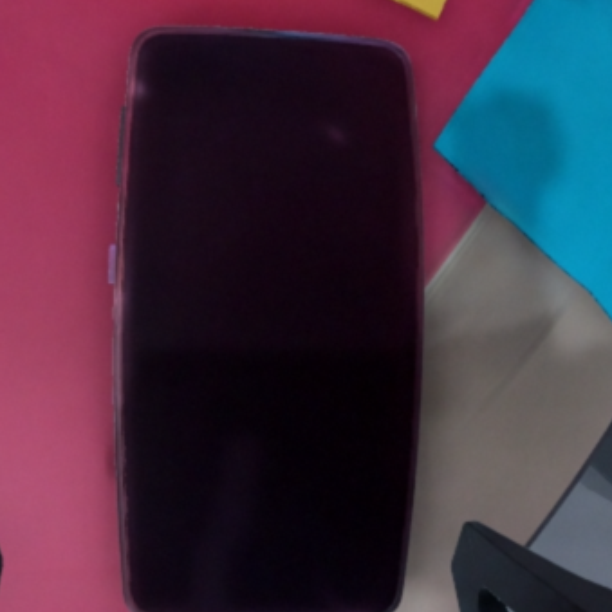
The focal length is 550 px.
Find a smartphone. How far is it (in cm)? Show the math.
Location: (284, 421)
Opposite edges: (114, 324), (424, 324)
Apparent size = 424 − 114 = 310 px
Real size ≈ 8.0 cm
Depth = focal length × real size ÷ apparent size = 550 × 8.0 ÷ 310 = 14.2 cm
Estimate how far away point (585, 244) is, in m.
0.150
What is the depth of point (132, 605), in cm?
13.7
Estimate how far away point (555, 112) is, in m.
0.148
